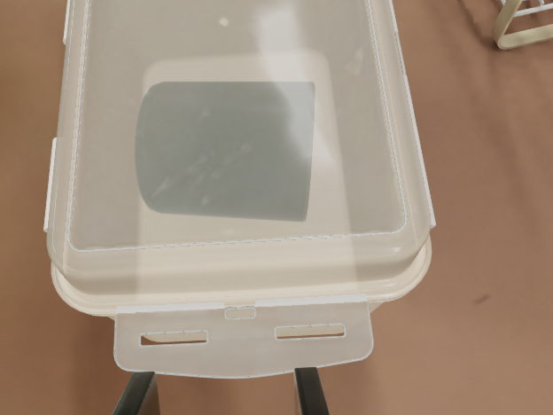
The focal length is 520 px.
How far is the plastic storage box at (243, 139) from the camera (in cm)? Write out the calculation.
Physical span: about 13.7 cm
Opposite edges: (53, 139), (419, 139)
Apparent span = 419 - 53 = 366 px
Depth = focal length * physical span / apparent span = 520 * 13.7 / 366 = 19.5 cm
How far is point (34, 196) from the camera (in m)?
0.345
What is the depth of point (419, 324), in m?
0.297
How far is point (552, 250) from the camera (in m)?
0.307
